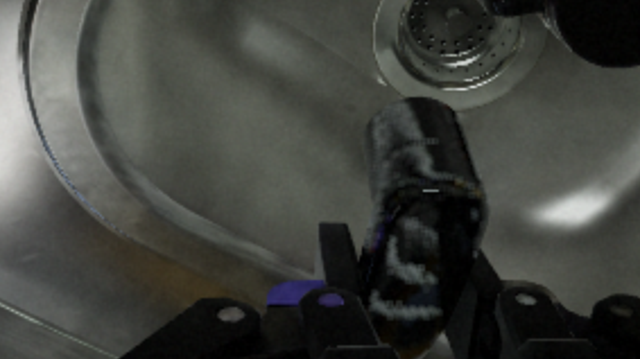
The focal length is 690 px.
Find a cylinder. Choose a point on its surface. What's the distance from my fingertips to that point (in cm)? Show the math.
Where the fingertips would meet: pixel (389, 260), depth ~ 16.9 cm
Cylinder: pixel (401, 267), depth ~ 13.3 cm
Ahead = object depth - fingertip depth = 13.3 - 16.9 = -3.6 cm
Right of the fingertips ~ -0.4 cm
Down from the fingertips ~ -0.6 cm
Straight-line distance = sqrt(ahead**2 + right**2 + down**2) = sqrt((-3.6)**2 + (-0.4)**2 + (-0.6)**2) = 3.7 cm
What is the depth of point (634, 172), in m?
0.467
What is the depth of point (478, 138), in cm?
46.6
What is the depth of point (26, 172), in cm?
29.8
